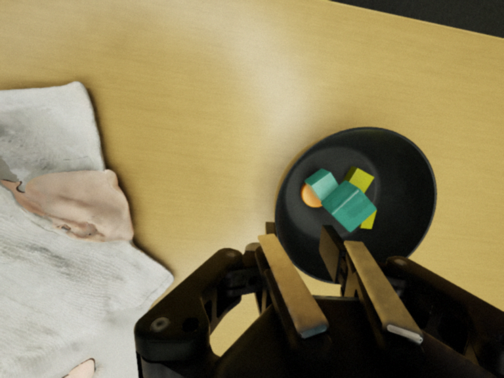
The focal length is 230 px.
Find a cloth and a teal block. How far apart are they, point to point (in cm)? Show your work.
Cloth: pixel (83, 201), depth ~ 25.1 cm
Teal block: pixel (347, 196), depth ~ 23.4 cm
Offset in the image plane ~ 28.0 cm
Depth offset = 25.1 - 23.4 = 1.7 cm
Total distance = sqrt(offset in the image plane**2 + depth offset**2) = sqrt(28.0**2 + 1.7**2) = 28.1 cm
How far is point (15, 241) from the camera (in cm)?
22.9
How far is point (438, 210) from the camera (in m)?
0.322
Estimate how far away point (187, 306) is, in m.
0.082
